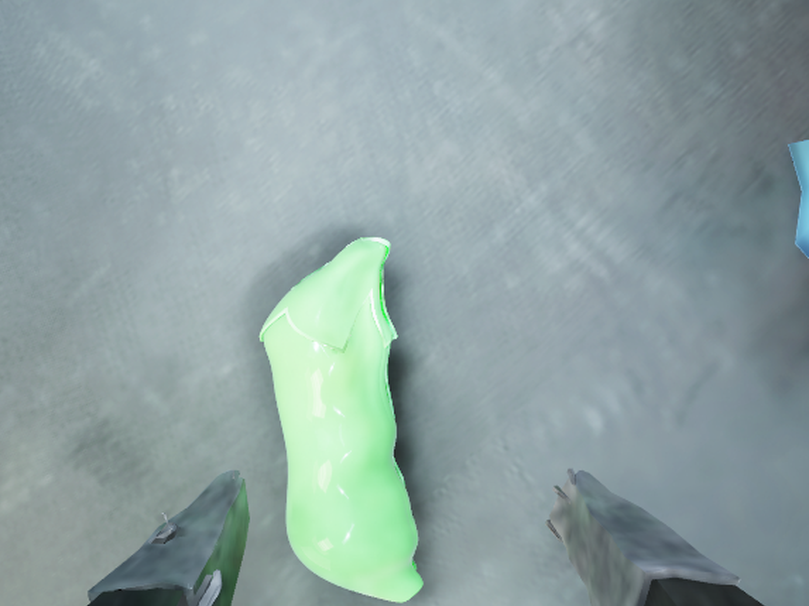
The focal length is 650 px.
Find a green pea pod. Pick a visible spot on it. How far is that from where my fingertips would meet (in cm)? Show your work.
Where the fingertips would meet: at (398, 479), depth: about 11.7 cm
Green pea pod: at (350, 332), depth: about 14.4 cm
Ahead = object depth - fingertip depth = 14.4 - 11.7 = 2.7 cm
Right of the fingertips: about -0.9 cm
Down from the fingertips: about -2.6 cm
Distance = sqrt(ahead^2 + right^2 + down^2) = sqrt(2.7^2 + (-0.9)^2 + (-2.6)^2) = 3.9 cm
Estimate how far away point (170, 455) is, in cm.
18.0
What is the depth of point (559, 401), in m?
0.177
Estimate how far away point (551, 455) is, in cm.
17.8
